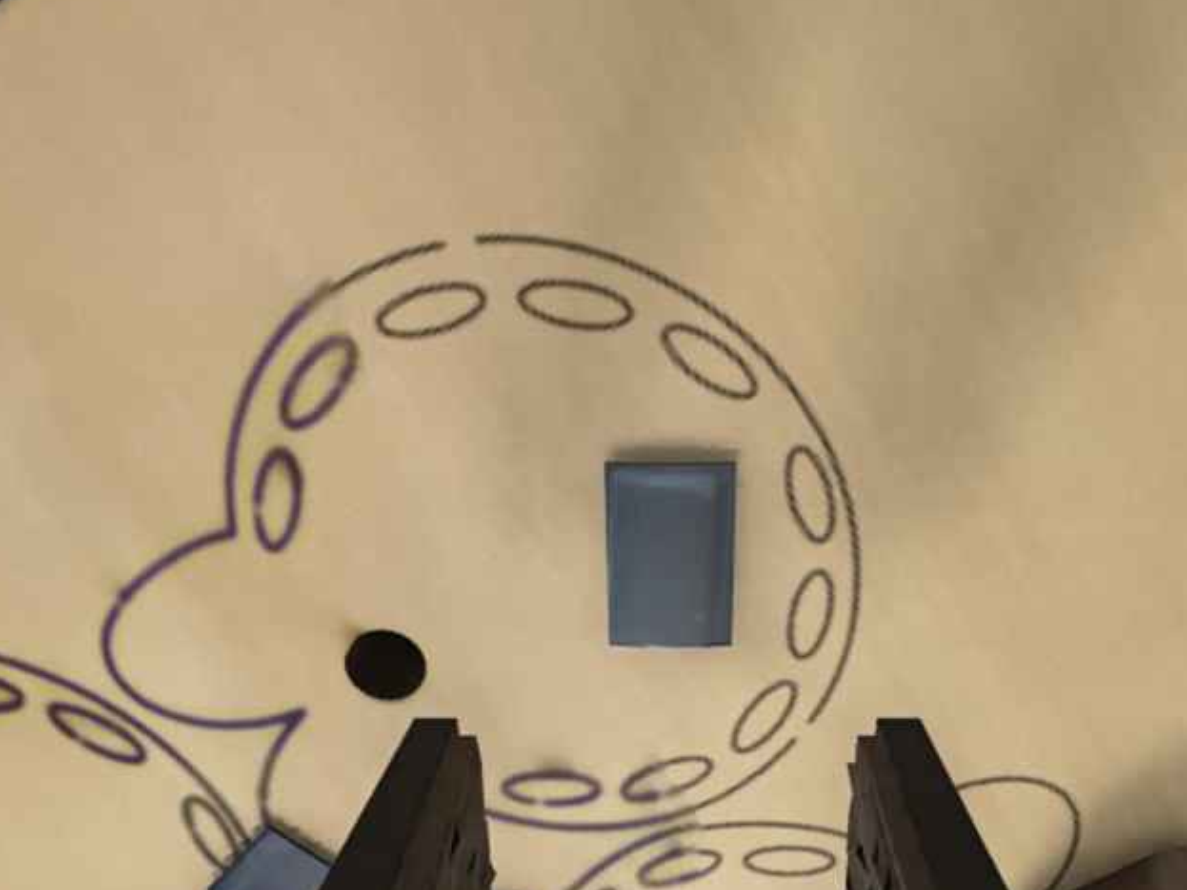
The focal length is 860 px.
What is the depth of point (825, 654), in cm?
11.2
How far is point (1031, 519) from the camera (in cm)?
10.6
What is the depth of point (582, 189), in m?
0.09
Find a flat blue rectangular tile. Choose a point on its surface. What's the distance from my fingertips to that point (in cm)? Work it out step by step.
Where the fingertips would meet: at (668, 835), depth ≈ 8.4 cm
Flat blue rectangular tile: at (669, 603), depth ≈ 10.7 cm
Forward = object depth - fingertip depth = 10.7 - 8.4 = 2.3 cm
Right of the fingertips ≈ 0.0 cm
Down from the fingertips ≈ -1.8 cm
Total distance = √(forward² + right² + down²) = √(2.3² + 0.0² + (-1.8)²) = 2.9 cm
